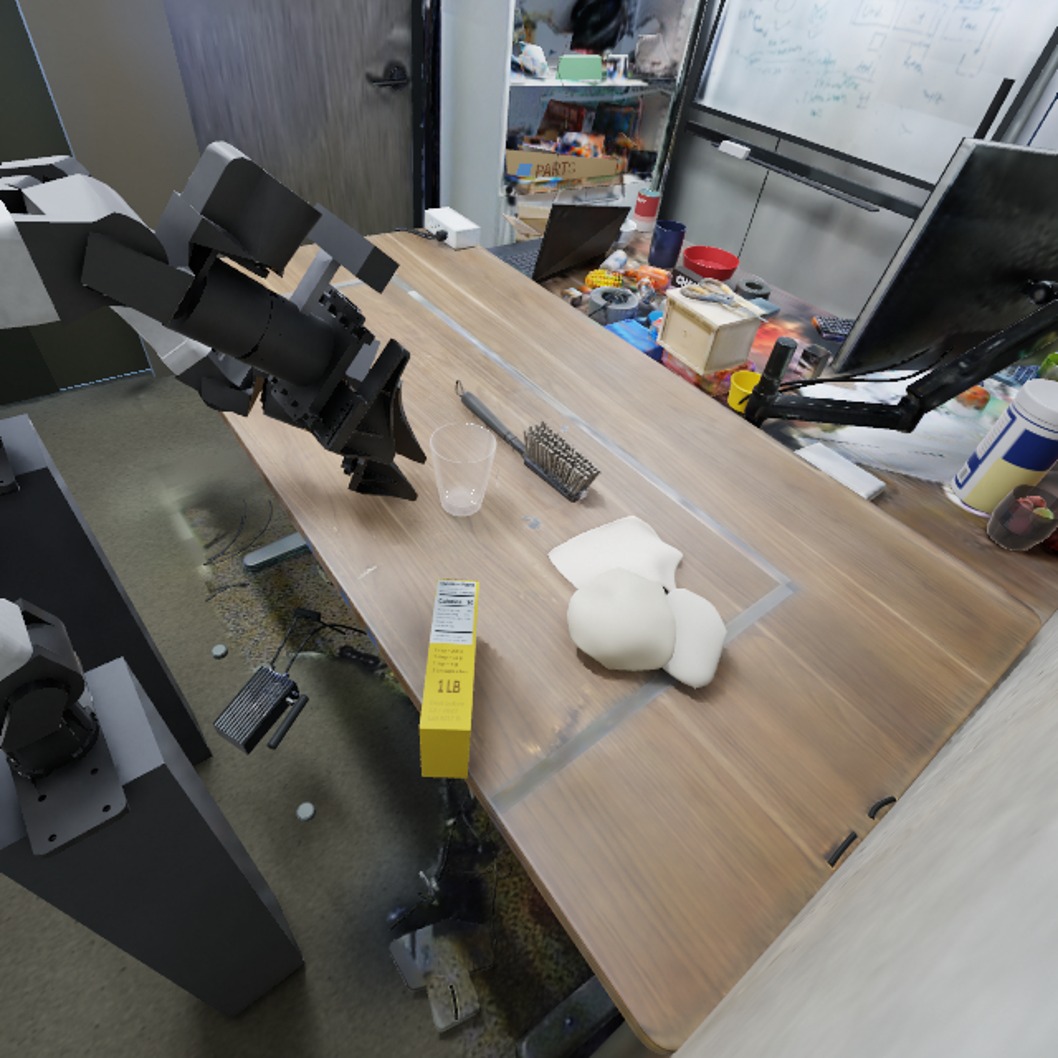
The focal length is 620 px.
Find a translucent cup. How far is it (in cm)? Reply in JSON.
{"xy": [462, 471], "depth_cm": 77.0}
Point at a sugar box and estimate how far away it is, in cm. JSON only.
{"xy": [453, 671], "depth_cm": 56.4}
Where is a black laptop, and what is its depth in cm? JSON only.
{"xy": [556, 255], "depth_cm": 151.4}
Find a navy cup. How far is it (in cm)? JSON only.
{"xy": [670, 233], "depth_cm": 165.9}
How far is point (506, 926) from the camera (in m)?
1.265
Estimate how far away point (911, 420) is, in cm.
108.0
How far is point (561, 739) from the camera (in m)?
0.632
